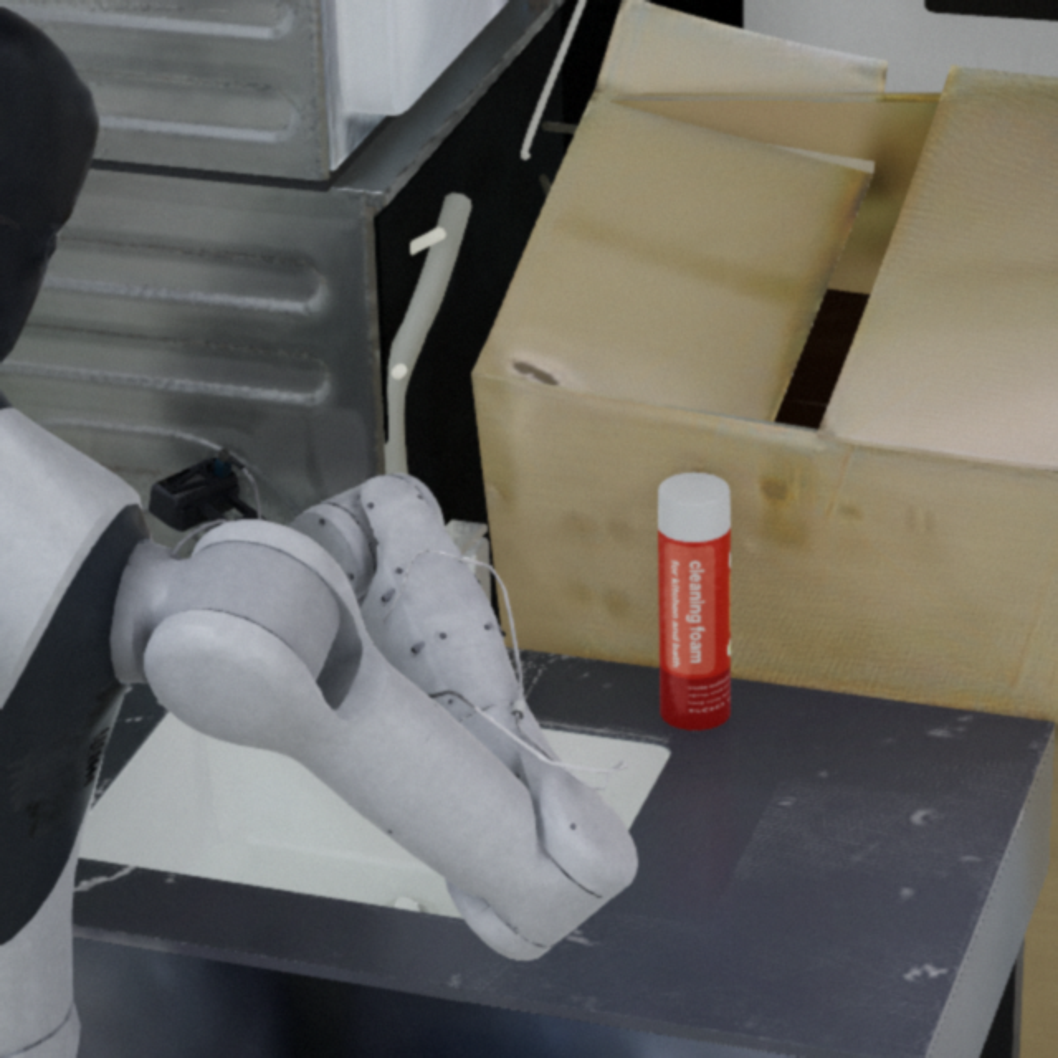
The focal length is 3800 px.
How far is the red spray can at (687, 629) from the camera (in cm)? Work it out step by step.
Physical span ≈ 5.8 cm
Edge pixels: (660, 629), (730, 629)
Apparent span = 730 - 660 = 70 px
Distance = focal length · physical span / apparent span = 3800 · 5.8 / 70 = 314.9 cm
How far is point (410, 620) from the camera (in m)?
2.758
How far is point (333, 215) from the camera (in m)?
3.481
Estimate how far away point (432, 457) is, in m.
3.723
